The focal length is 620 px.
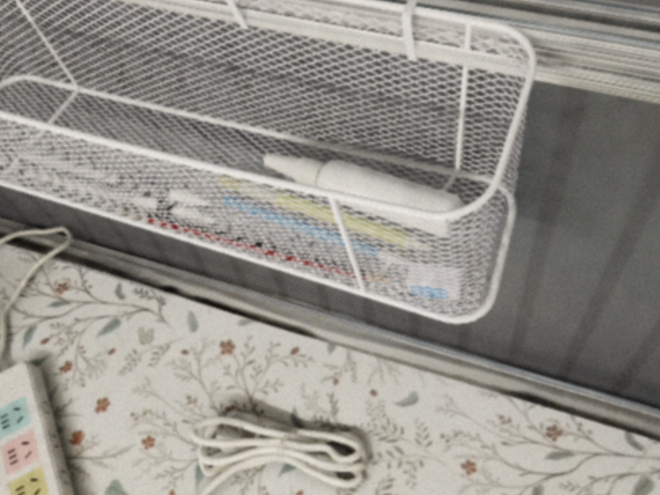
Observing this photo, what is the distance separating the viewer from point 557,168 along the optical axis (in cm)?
38.0

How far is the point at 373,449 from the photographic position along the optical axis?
0.64 meters

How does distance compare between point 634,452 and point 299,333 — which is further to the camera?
point 299,333

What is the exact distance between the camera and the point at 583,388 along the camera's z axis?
2.111 ft

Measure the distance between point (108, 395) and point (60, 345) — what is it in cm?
9.8

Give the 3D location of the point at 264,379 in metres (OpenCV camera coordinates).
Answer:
(-0.071, 0.147, 0.698)

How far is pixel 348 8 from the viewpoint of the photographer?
0.984 ft

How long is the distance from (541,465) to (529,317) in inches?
6.01

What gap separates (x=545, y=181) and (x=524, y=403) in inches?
12.60

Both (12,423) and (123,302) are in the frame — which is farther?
(123,302)

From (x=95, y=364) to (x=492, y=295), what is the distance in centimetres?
56.1

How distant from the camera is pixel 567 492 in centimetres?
58.1

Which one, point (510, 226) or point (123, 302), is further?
point (123, 302)

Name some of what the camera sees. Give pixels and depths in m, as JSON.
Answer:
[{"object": "white mesh hanging basket", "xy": [334, 198], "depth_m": 0.250}, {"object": "white power strip cord", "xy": [20, 233], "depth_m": 0.868}, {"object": "long white power strip", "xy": [29, 483], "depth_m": 0.652}, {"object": "bundled white cable", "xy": [240, 434], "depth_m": 0.651}]

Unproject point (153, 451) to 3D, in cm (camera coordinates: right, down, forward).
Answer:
(-18.5, 21.6, 67.8)

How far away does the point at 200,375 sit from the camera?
2.344 feet

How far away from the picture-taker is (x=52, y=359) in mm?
758

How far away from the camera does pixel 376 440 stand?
64.1 centimetres
